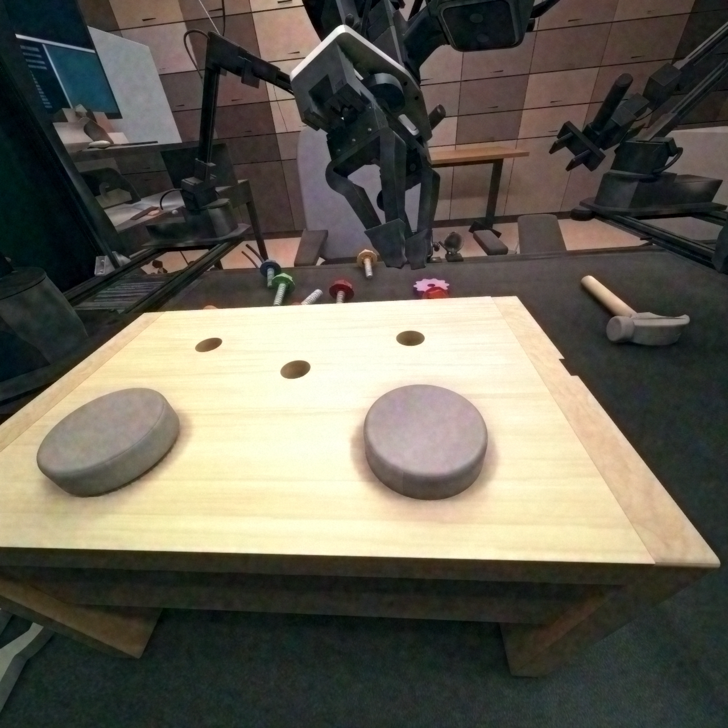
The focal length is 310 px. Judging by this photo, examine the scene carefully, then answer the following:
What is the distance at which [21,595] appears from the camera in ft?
0.352

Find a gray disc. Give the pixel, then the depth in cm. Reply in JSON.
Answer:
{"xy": [92, 441], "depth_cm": 8.8}

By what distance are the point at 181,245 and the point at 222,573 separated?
0.796 meters

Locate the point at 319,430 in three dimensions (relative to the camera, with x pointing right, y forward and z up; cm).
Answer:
(-1.4, 9.9, -2.1)

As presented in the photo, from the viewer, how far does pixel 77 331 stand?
0.350m

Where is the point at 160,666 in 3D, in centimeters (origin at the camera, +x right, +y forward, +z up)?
(-10.1, 15.4, -14.9)

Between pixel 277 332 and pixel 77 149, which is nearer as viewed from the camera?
pixel 277 332

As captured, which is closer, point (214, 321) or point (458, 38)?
point (214, 321)

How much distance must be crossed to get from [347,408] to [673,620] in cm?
19.8

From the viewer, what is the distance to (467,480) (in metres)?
0.077

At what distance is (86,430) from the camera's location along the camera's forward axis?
3.60 inches

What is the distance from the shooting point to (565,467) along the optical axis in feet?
0.270

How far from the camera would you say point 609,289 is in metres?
0.429

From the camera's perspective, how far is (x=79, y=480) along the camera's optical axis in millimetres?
82

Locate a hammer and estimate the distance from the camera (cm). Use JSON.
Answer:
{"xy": [626, 327], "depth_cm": 31.4}

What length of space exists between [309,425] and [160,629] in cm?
16.5

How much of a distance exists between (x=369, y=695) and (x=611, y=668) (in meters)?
0.110

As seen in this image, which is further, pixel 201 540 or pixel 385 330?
pixel 385 330

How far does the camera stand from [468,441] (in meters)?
0.079
